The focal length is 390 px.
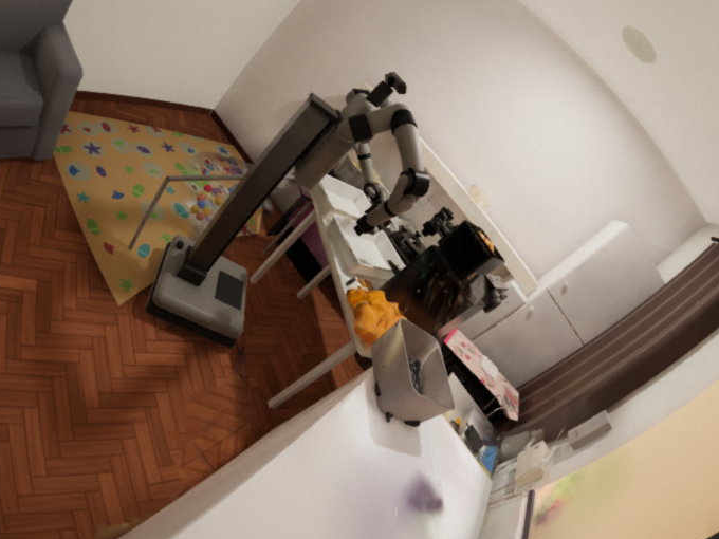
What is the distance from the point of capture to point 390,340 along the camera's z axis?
4.057ft

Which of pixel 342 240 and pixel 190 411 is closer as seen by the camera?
pixel 190 411

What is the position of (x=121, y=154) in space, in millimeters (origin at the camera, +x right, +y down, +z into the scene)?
(-1550, -761, 2125)

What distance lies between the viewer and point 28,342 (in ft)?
3.626

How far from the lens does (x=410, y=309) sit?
1637mm

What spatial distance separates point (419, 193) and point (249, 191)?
0.697 m

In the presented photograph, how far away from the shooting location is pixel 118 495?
104.3 cm

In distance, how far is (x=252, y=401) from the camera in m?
1.796

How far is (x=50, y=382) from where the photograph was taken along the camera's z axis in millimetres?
1099

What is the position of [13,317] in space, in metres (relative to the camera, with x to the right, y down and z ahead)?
(-1.382, 0.183, 1.103)

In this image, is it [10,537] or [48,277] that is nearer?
[10,537]

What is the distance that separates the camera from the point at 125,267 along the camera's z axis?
1.695 m

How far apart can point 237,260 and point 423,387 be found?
155.8 cm

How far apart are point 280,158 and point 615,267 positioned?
1.830 metres

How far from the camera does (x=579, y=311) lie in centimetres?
196.9

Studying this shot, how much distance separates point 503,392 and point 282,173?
5.112ft

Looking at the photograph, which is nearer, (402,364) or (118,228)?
(402,364)
